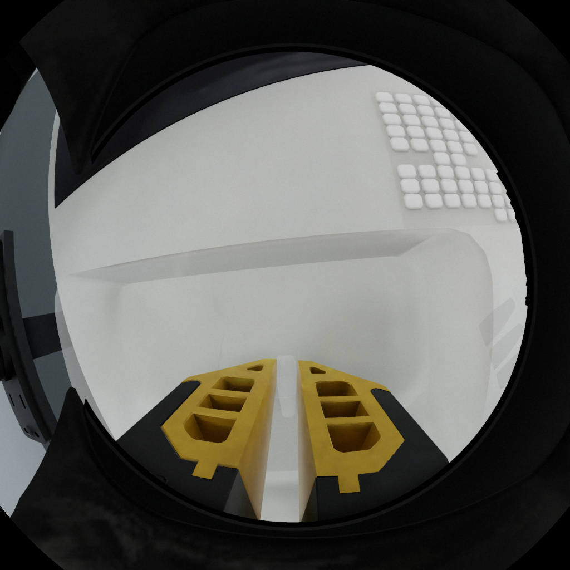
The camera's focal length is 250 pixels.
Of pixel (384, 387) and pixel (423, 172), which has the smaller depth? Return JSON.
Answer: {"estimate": "pixel (384, 387)"}
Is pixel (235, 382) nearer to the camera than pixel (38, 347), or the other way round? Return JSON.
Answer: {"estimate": "pixel (235, 382)"}
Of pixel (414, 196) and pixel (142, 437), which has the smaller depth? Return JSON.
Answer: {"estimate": "pixel (142, 437)"}
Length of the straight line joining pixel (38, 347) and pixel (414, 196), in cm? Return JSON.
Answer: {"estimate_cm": 33}
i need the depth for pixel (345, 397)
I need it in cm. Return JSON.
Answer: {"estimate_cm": 6}
